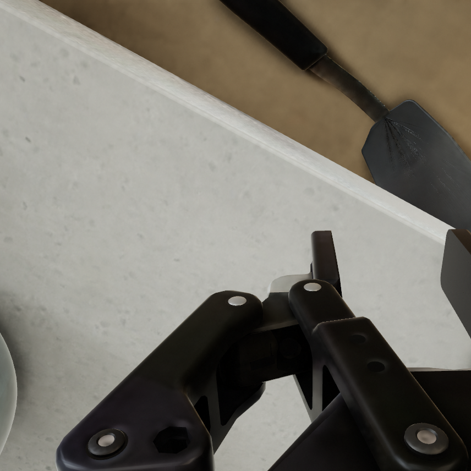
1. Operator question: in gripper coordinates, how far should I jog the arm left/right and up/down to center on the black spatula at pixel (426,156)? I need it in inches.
right: 2.9 inches and down: 0.7 inches
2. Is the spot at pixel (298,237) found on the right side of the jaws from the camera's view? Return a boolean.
false
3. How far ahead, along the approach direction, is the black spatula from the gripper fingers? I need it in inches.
9.0 inches
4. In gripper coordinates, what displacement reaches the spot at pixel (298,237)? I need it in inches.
left: 1.1 inches, down: 0.9 inches and forward: 2.8 inches
